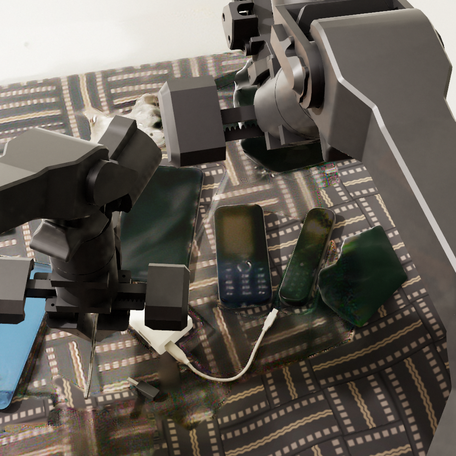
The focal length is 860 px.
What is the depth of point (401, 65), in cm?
43.2
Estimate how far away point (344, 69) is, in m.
0.428
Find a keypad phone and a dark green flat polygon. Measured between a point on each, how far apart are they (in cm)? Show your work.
Keypad phone: at (252, 258), depth: about 94.0 cm
Dark green flat polygon: at (372, 266), depth: about 90.7 cm
Gap across the image: about 12.7 cm
Depth gap = 94.0 - 90.7 = 3.3 cm
Straight-line distance = sqrt(gap across the image^2 + depth gap^2) = sqrt(12.7^2 + 3.3^2) = 13.1 cm
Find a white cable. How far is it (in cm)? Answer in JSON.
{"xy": [174, 349], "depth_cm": 88.1}
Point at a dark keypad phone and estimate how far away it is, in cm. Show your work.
Location: (308, 247)
Edge pixels: (293, 252), (322, 261)
Apparent span = sqrt((322 - 293)^2 + (261 - 252)^2) = 30 px
Actual span: about 3.4 cm
Distance from the camera = focal length * actual span / apparent span = 860 * 3.4 / 30 = 97.5 cm
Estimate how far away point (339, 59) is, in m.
0.431
